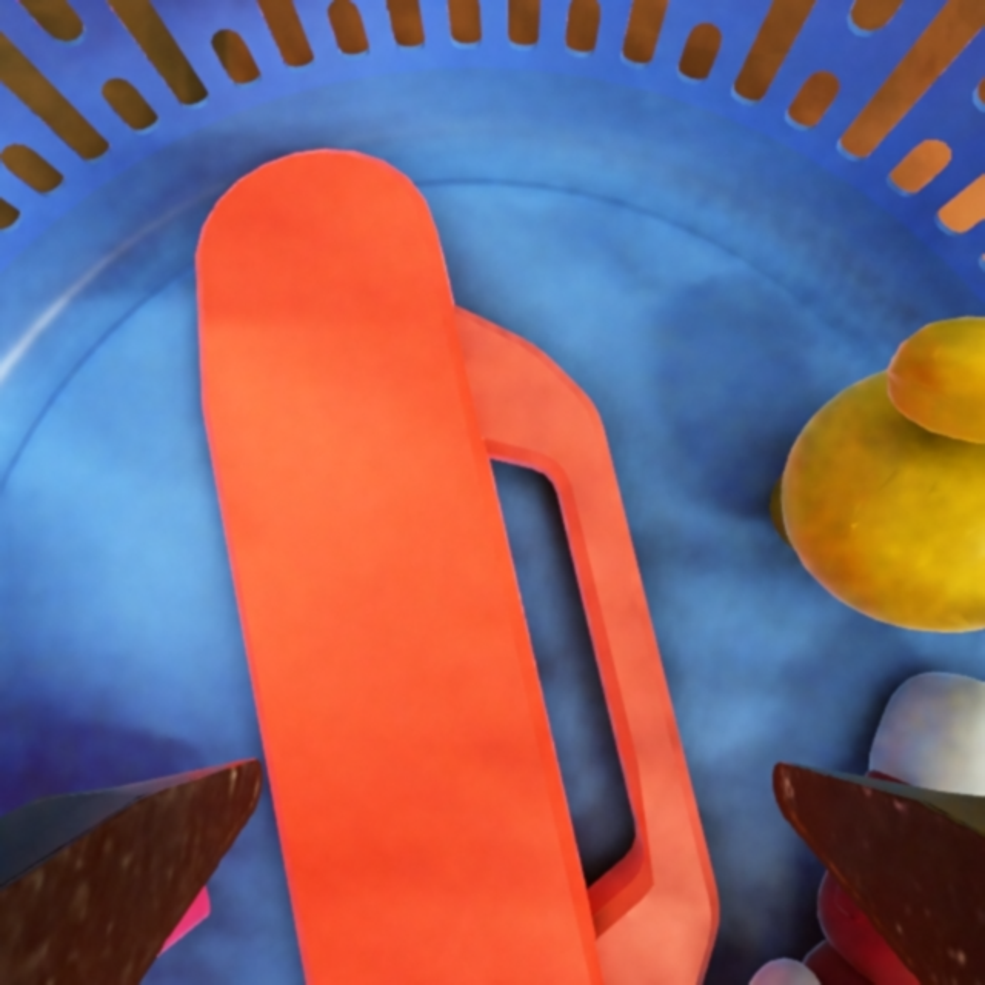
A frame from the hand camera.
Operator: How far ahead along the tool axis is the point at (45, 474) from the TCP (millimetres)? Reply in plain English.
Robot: In the gripper's forward direction, the gap from the tips to the point at (45, 474) measures 71 mm.
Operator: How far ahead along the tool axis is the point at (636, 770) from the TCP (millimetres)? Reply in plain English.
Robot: In the gripper's forward direction, the gap from the tips to the point at (636, 770) measures 47 mm.
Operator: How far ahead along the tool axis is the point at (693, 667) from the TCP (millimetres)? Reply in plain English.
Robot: In the gripper's forward direction, the gap from the tips to the point at (693, 667) measures 64 mm.
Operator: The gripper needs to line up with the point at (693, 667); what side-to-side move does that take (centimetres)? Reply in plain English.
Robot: Measured sideways from the fingers, the position of the point at (693, 667) is 5.5 cm to the right.
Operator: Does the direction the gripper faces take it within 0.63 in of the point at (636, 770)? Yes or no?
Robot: No.
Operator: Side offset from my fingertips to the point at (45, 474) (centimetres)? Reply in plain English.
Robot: Relative to the jaws, the side-to-side position of the point at (45, 474) is 14.7 cm to the left.
